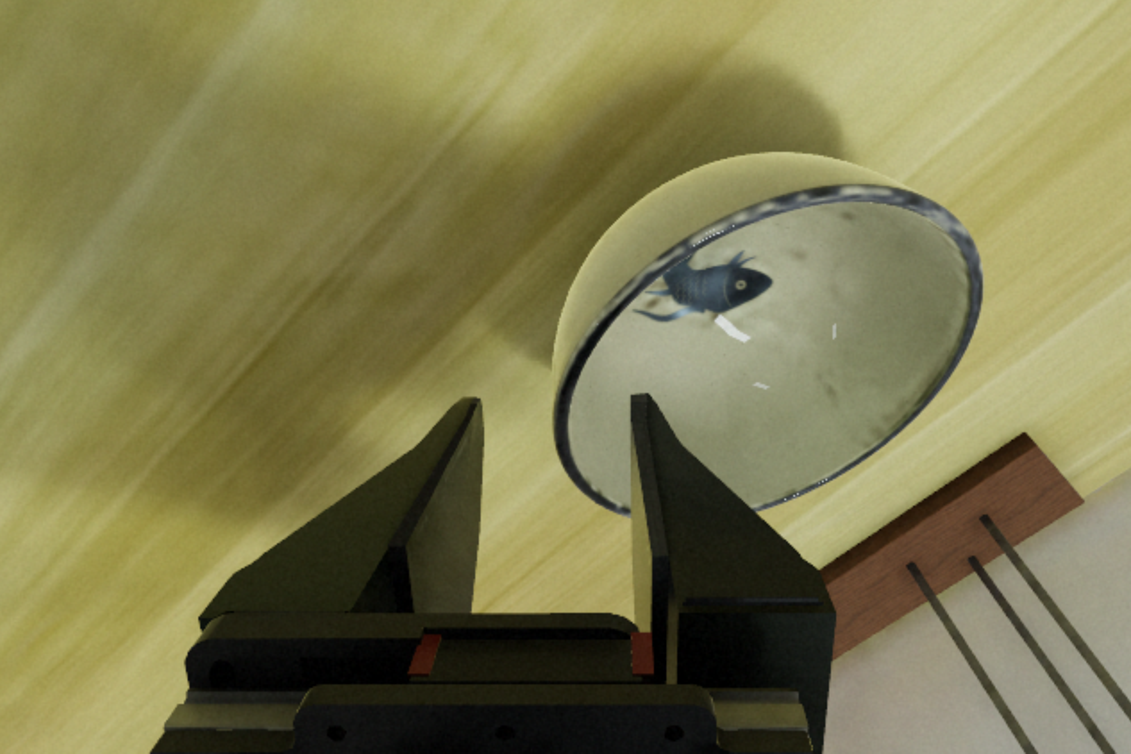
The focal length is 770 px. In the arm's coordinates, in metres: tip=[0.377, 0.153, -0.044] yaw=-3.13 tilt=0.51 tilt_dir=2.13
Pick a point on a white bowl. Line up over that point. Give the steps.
White bowl: at (813, 331)
Spot straight below the gripper: (553, 422)
Offset right in the image ≈ 0.089 m
Offset up in the image ≈ -0.018 m (measured parallel to the ground, though from here the point appears above the landing spot)
Image right, in the arm's axes = (cos(yaw), sin(yaw)) = (cos(-3.13), sin(-3.13)) = (-1.000, -0.012)
Image up, in the arm's axes = (-sin(yaw), cos(yaw)) = (0.012, -1.000)
Move = offset right × image right + offset up × image up = 0.089 × (-1.000, -0.012) + (-0.018) × (0.012, -1.000) = (-0.089, 0.017) m
Goal = tip + move = (0.377, 0.153) + (-0.089, 0.017) = (0.288, 0.170) m
Length of the move = √((-0.089)² + 0.017²) = 0.091 m
Already lined up (within 0.02 m)? 0.091 ≥ 0.02, so no
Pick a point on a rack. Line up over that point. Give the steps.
Rack: at (969, 511)
Spot straight below the gripper: (553, 422)
Offset right in the image ≈ 0.221 m
Offset up in the image ≈ -0.197 m
Image right, in the arm's axes = (cos(yaw), sin(yaw)) = (cos(-3.13), sin(-3.13)) = (-1.000, -0.012)
Image up, in the arm's axes = (-sin(yaw), cos(yaw)) = (0.012, -1.000)
Move = offset right × image right + offset up × image up = 0.221 × (-1.000, -0.012) + (-0.197) × (0.012, -1.000) = (-0.223, 0.194) m
Goal = tip + move = (0.377, 0.153) + (-0.223, 0.194) = (0.154, 0.347) m
Length of the move = √((-0.223)² + 0.194²) = 0.296 m
Already lined up (within 0.02 m)? 0.296 ≥ 0.02, so no
